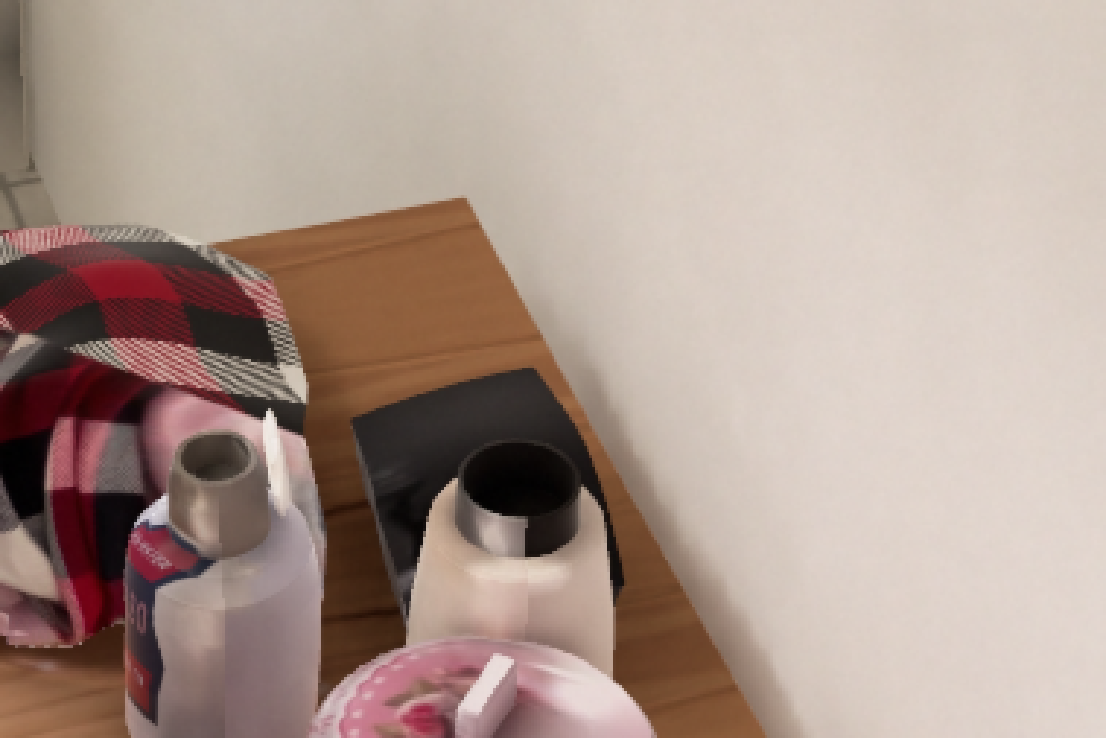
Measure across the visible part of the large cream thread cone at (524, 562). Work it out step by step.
Actual size ≈ 8.1 cm
Edges: (511, 641), (544, 444)
Size in the image = √((544 - 511)² + (641 - 444)²) = 200 px
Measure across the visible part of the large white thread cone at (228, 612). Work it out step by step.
Actual size ≈ 8.3 cm
Edges: (126, 612), (320, 612)
Size in the image = 320 - 126 = 194 px
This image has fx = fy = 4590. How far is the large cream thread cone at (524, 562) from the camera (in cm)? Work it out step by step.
Depth = focal length × actual size / size in the image = 4590 × 8.1 / 200 = 185.9 cm
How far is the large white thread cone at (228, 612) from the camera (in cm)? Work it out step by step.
Depth = focal length × actual size / size in the image = 4590 × 8.3 / 194 = 196.4 cm
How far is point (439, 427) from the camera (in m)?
2.10
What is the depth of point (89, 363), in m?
2.11
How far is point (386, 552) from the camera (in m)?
2.07
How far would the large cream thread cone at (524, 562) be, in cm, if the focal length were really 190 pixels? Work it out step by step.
Depth = focal length × actual size / size in the image = 190 × 8.1 / 200 = 7.7 cm
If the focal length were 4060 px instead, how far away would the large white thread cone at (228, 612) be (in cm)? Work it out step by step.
Depth = focal length × actual size / size in the image = 4060 × 8.3 / 194 = 173.7 cm
